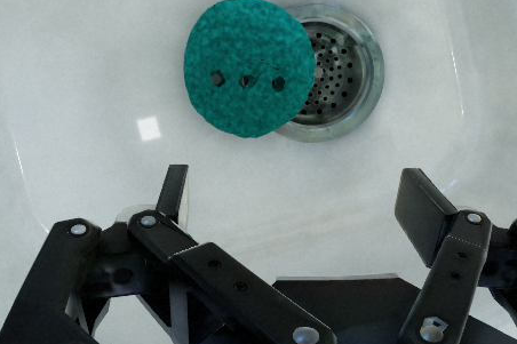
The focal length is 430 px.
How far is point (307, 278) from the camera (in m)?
0.097
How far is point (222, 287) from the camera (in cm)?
8.2
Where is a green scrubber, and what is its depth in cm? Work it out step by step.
Pixel: (264, 45)
Edge pixels: (227, 132), (270, 2)
Size in the image = √((270 − 227)² + (132 − 2)²) = 137 px
True size ≈ 9.3 cm
Depth = focal length × true size ÷ size in the image = 430 × 9.3 ÷ 137 = 29.2 cm
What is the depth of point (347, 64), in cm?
35.5
